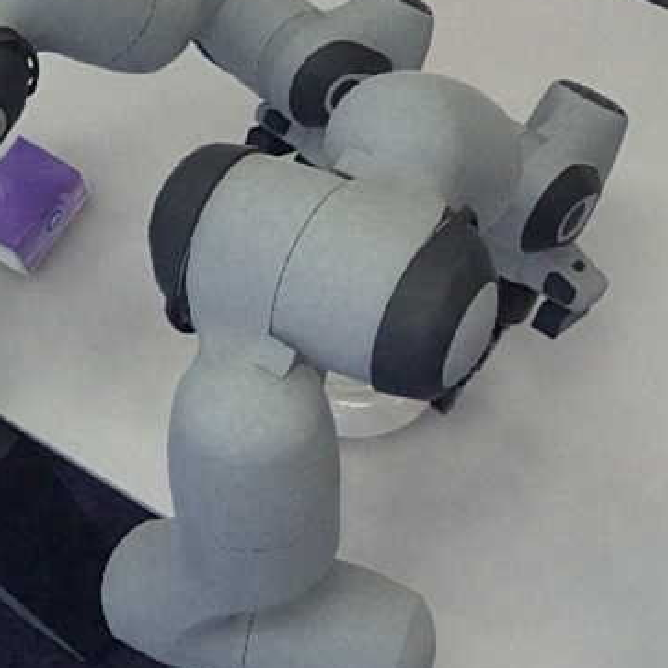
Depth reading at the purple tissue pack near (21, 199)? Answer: 58.6 inches
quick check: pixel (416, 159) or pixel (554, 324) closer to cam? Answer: Pixel (416, 159)
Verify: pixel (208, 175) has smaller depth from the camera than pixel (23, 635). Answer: Yes
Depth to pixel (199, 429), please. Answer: 31.1 inches
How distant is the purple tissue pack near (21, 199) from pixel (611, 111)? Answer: 25.7 inches
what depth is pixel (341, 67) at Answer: 47.2 inches
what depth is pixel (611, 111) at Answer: 46.7 inches
